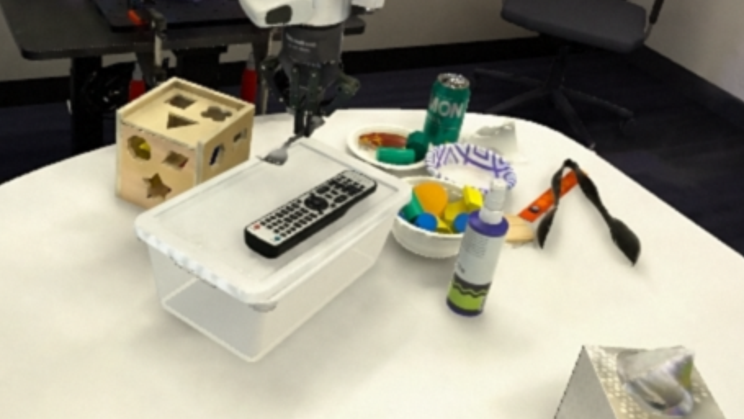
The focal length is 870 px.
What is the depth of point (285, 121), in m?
1.519
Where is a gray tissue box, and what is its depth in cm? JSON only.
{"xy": [654, 413], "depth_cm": 84.1}
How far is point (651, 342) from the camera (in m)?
1.138
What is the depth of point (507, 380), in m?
1.040
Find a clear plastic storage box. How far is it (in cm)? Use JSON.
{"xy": [247, 331], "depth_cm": 97.1}
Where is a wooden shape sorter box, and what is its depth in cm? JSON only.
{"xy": [157, 120], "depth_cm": 119.7}
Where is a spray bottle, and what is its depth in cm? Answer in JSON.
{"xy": [486, 228], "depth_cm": 106.4}
